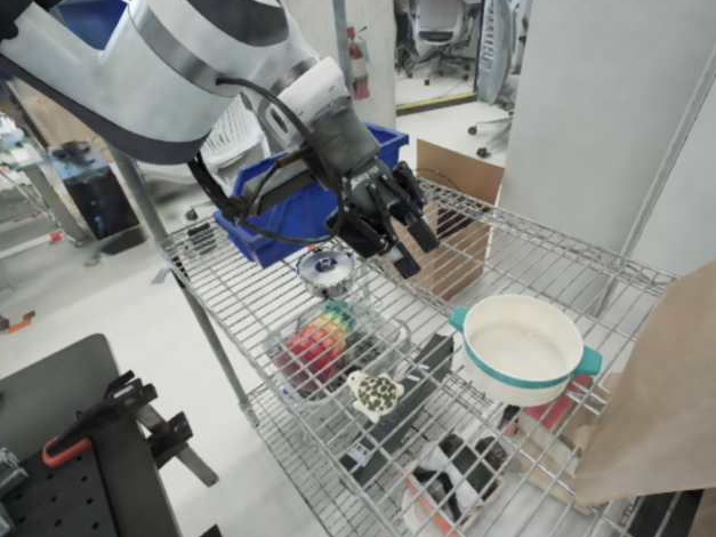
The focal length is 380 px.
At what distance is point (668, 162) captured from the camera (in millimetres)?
1017

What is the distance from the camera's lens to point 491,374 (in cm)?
40.4

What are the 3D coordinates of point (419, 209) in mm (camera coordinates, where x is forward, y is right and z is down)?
(423, 69, -66)

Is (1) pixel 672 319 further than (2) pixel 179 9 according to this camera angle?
Yes

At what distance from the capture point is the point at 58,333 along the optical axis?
1591mm

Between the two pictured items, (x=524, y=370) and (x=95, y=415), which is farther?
(x=524, y=370)

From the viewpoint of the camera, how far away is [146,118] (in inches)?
11.98

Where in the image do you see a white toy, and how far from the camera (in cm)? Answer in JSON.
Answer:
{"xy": [368, 390], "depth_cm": 42.3}

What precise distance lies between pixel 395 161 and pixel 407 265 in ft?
1.323

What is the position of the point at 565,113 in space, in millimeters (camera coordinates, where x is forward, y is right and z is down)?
(1153, 634, -472)

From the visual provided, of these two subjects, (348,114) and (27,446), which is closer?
(348,114)

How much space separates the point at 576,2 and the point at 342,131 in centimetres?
105.0

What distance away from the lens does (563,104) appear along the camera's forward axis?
45.10 inches

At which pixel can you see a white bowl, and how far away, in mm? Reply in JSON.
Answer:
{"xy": [547, 353], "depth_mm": 470}

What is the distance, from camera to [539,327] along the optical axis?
482mm

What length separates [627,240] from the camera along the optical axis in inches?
46.81

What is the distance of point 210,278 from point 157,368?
0.511m

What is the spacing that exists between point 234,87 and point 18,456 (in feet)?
1.422

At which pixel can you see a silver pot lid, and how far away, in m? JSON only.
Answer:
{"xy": [332, 270], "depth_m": 0.584}

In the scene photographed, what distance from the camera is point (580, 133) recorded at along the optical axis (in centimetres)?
114.7
